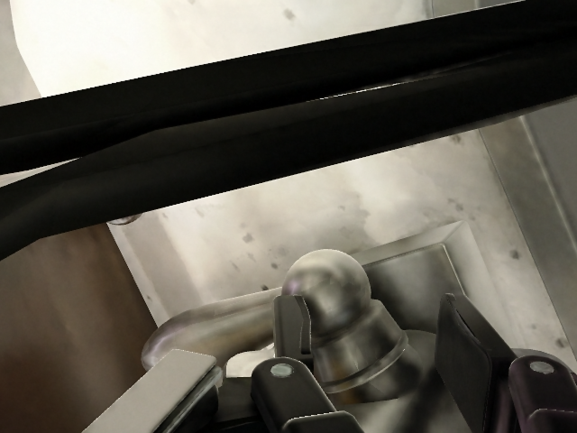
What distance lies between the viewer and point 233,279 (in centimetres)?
25.2

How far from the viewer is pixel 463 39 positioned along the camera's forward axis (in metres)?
0.043

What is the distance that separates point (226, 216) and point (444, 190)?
3.52 inches

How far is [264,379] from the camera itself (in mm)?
118

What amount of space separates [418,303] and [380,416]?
0.043 meters

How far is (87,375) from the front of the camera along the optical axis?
0.257 meters

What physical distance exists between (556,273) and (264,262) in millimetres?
107

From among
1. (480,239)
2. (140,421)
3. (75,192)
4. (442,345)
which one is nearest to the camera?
(75,192)

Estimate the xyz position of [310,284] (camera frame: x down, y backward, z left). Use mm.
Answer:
(18, -164, -6)

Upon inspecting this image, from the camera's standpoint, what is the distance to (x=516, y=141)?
17.0cm

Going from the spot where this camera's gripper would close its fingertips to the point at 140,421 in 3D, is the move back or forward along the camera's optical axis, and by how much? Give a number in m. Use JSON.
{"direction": "back", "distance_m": 0.072}

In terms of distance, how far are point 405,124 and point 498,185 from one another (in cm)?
15.0

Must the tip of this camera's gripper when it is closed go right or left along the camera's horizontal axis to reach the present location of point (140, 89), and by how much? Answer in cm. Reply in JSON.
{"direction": "left", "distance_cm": 3.2}

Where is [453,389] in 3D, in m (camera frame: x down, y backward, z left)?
(0.043, -0.156, -0.041)

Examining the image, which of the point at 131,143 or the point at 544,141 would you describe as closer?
the point at 131,143

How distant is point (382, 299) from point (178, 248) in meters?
0.105

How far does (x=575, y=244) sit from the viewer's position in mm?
171

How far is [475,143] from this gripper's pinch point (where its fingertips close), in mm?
60

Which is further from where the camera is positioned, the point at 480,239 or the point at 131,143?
the point at 480,239

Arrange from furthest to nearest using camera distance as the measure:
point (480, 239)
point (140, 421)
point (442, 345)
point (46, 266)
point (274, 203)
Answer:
point (46, 266), point (274, 203), point (480, 239), point (442, 345), point (140, 421)

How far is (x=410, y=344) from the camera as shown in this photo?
180mm

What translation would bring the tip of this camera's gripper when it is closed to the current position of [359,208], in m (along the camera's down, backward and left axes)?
(-0.032, -0.038, -0.002)

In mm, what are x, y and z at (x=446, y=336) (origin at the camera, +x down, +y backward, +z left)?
(31, -161, -41)

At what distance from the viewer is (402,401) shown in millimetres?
160

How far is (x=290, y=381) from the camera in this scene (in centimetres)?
11.7

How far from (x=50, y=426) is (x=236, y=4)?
0.172m

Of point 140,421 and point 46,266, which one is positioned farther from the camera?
point 46,266
